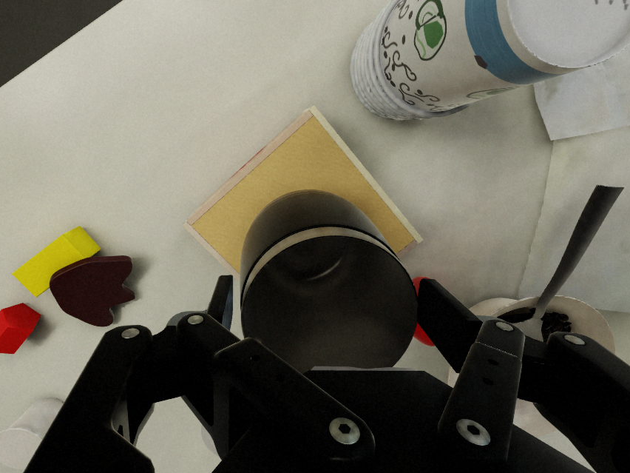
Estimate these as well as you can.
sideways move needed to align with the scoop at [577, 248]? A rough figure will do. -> 8 in to the right.
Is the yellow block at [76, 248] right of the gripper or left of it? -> Left.
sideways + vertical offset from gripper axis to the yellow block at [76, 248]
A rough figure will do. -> 8 in to the left and 1 in down.
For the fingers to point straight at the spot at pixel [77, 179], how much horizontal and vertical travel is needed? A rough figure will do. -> 8 in to the left and 1 in up.
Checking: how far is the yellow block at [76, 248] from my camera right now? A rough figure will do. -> Approx. 11 in.
